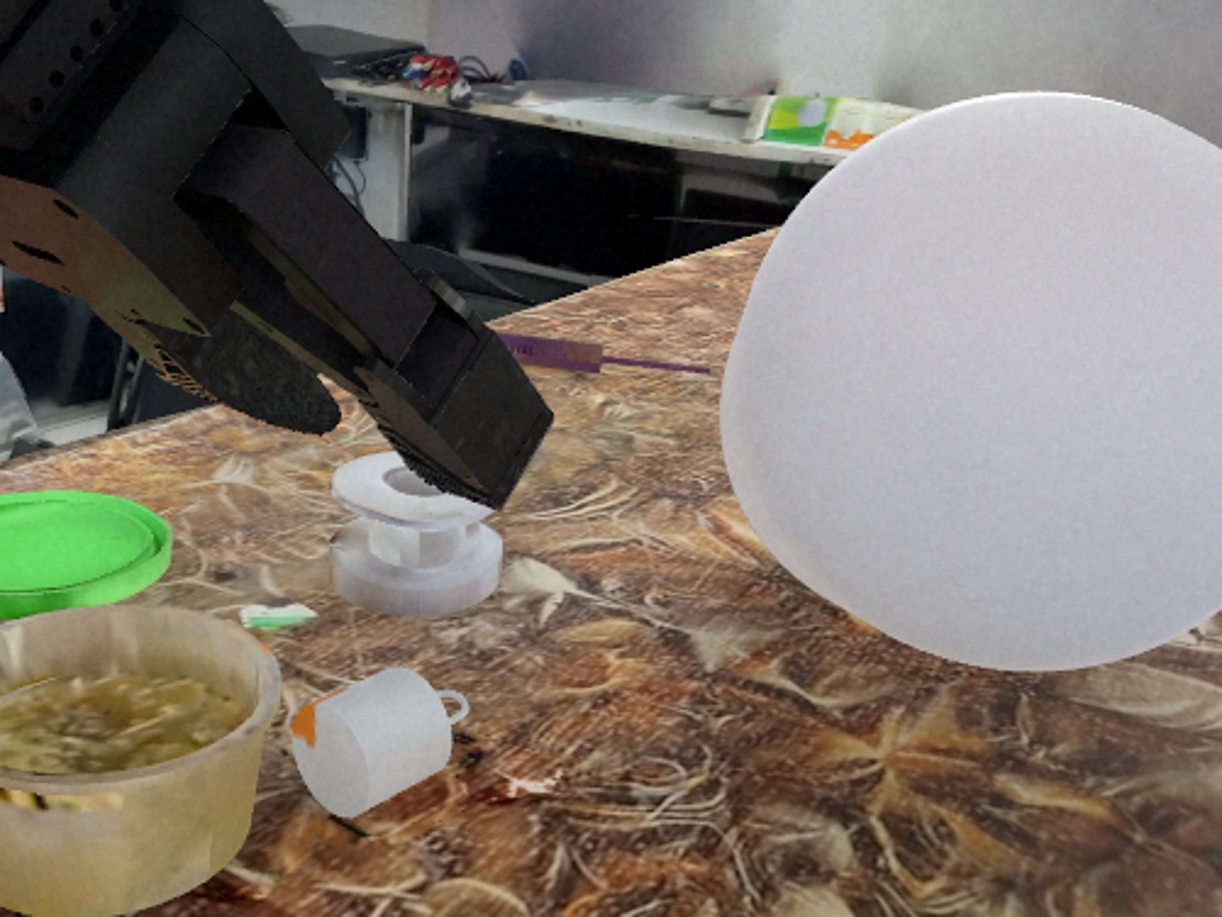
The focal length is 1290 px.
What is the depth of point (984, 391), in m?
0.259
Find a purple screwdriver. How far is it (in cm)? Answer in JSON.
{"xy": [532, 345], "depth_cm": 59.5}
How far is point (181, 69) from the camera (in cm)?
23.8
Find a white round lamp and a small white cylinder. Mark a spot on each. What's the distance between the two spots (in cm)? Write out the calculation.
White round lamp: at (1120, 440), depth ≈ 25.6 cm
Small white cylinder: at (398, 742), depth ≈ 27.5 cm
Gap in the image plane ≈ 15.8 cm
Depth gap = 27.5 - 25.6 = 1.9 cm
Total distance = √(gap in the image plane² + depth gap²) = √(15.8² + 1.9²) = 15.9 cm
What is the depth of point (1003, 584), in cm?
26.1
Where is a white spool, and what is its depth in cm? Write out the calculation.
Pixel: (428, 537)
Edges: (334, 534), (499, 534)
Apparent size = 499 - 334 = 165 px
Real size ≈ 5.0 cm
Distance from the camera = focal length × real size / apparent size = 1290 × 5.0 / 165 = 39.1 cm
